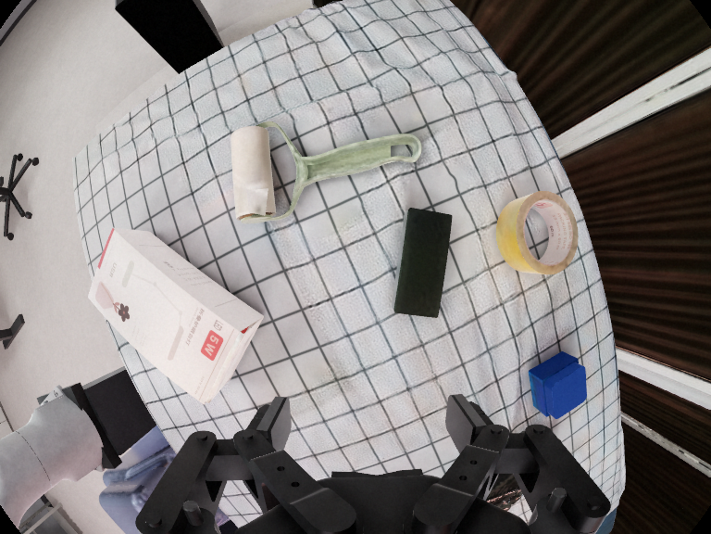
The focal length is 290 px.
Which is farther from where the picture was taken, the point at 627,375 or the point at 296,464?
the point at 627,375

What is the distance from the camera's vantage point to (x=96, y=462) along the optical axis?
304 mm

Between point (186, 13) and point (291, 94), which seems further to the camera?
point (186, 13)

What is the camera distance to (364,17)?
0.315 metres

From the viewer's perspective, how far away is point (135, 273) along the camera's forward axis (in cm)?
25.3

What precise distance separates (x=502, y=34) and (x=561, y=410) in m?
0.733

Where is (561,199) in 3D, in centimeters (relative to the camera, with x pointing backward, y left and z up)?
(-27.6, -23.8, 7.7)

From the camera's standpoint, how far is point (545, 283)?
330mm

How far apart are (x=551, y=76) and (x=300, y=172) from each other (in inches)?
24.96

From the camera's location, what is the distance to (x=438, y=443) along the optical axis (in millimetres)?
337

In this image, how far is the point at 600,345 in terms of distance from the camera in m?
0.333

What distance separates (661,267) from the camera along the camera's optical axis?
0.419 meters

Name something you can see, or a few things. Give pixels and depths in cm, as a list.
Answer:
- white lamp box (168,307): 25.4 cm
- blue block (566,387): 27.8 cm
- whiteboard eraser (418,292): 29.8 cm
- lint roller (253,172): 28.3 cm
- yellow tape roll (511,244): 29.2 cm

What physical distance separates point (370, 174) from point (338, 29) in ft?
0.747

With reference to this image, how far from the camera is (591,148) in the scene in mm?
544

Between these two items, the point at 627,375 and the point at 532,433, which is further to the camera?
the point at 627,375

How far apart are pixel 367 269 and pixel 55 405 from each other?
0.594 meters

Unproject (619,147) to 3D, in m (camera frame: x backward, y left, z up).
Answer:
(-0.448, -0.614, 0.276)
